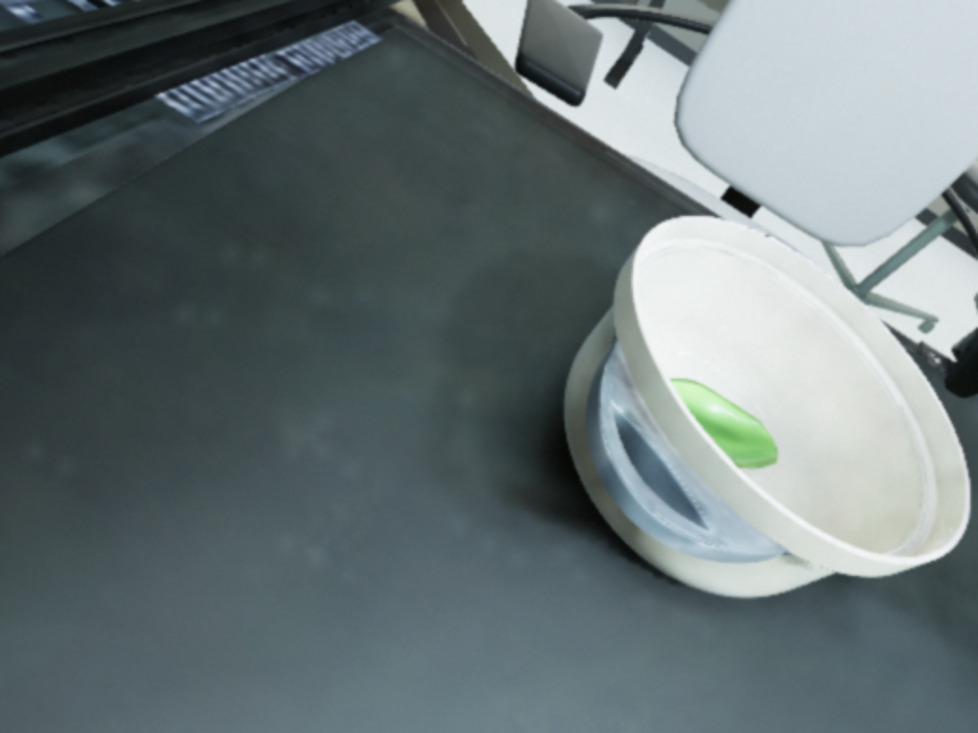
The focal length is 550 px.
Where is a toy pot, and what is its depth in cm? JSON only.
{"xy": [715, 519], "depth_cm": 11.9}
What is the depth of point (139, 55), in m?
0.178
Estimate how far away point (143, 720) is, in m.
0.101
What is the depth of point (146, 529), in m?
0.118
